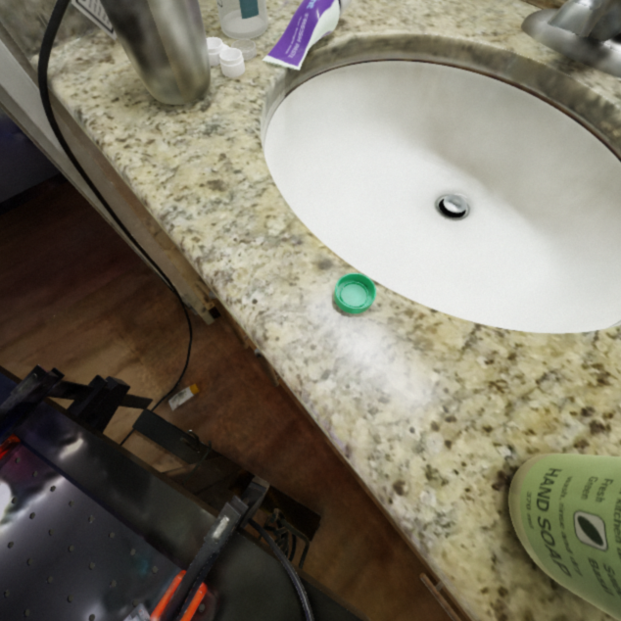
Input: Report the depth value at the spot at <69, 352>. [centimeters]
Output: 101.0cm
Input: Report the depth value at the spot at <106, 444>. [centimeters]
Output: 26.0cm
Input: Report the depth value at the spot at <59, 302>. [centimeters]
Output: 109.9cm
Input: Report the depth value at the spot at <20, 327>. [centimeters]
Output: 104.5cm
Input: Report the depth value at the spot at <169, 185>. [centimeters]
Output: 25.4cm
Input: Report the depth value at the spot at <453, 129>. [centimeters]
Output: 44.7cm
Input: Estimate depth: the spot at <59, 544>. [centimeters]
Output: 21.7cm
Input: Measure the straight-line distance from the spot at <59, 544> to the spot at <69, 352>. [centimeters]
Output: 108.1cm
